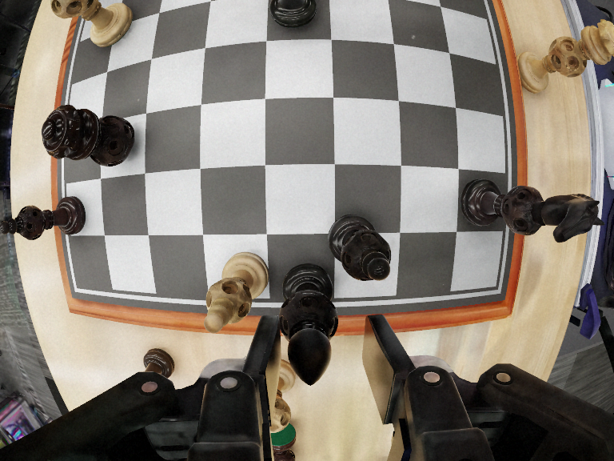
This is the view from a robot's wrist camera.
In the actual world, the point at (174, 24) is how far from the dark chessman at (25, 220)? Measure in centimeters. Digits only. 15.7
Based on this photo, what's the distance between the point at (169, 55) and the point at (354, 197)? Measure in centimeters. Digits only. 15.0
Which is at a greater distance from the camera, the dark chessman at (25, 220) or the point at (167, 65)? point at (167, 65)
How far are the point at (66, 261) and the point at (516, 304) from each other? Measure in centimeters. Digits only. 37.5
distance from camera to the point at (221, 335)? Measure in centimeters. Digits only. 19.5
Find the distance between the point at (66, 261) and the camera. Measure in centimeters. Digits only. 16.6
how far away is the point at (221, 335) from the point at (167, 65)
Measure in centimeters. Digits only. 19.3
